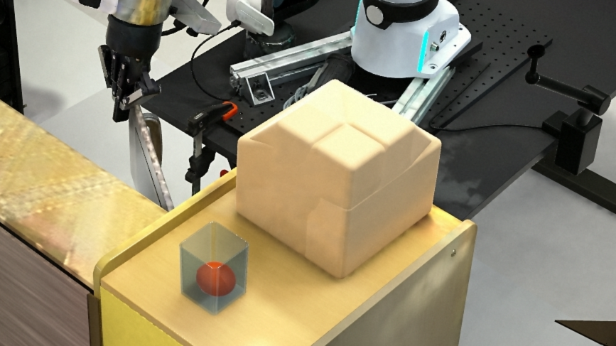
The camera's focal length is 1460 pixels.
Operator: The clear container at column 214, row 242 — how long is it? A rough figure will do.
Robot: 0.1 m
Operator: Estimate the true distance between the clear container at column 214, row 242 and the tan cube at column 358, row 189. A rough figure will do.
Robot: 0.2 m
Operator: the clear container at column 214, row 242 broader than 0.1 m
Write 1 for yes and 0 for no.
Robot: 0
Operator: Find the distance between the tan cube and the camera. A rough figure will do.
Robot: 1.7 m
